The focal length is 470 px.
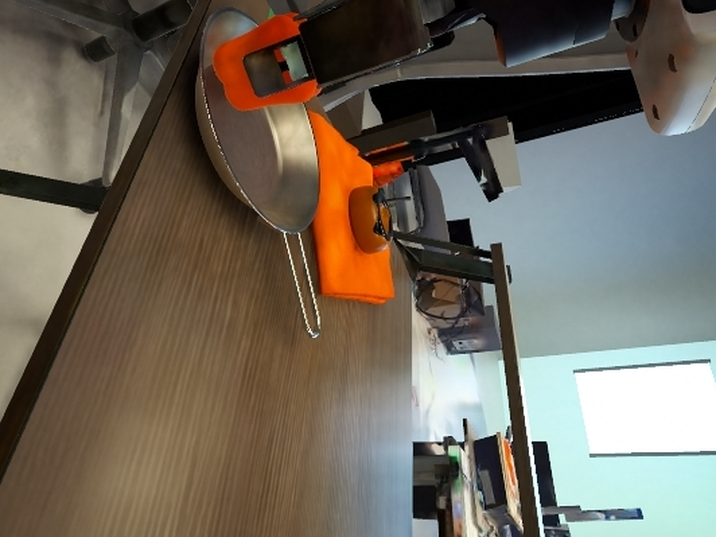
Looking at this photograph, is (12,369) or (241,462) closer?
(241,462)

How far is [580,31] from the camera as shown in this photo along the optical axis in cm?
21.9

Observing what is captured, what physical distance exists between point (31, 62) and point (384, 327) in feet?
3.005

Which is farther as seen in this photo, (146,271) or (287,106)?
(287,106)

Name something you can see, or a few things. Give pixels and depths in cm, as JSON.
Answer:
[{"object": "orange brown round toy", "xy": [372, 222], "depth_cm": 41.4}, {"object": "silver frying pan", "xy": [283, 152], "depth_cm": 35.1}]

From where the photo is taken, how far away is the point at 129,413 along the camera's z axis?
0.618 ft

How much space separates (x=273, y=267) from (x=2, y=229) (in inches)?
29.81

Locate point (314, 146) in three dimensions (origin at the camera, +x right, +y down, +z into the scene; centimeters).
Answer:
(-3.4, -9.3, 36.1)

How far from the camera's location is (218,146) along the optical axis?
0.239 metres

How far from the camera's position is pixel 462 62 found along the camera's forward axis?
0.792 m

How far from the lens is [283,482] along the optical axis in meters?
0.284

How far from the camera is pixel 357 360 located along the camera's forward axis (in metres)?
0.433

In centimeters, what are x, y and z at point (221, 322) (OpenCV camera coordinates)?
(-7.5, 3.0, 25.5)

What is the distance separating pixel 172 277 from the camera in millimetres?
226

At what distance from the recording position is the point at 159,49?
4.259 feet

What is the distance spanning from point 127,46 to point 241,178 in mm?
889

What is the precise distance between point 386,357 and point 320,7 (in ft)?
1.233

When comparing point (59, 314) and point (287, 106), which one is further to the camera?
point (287, 106)
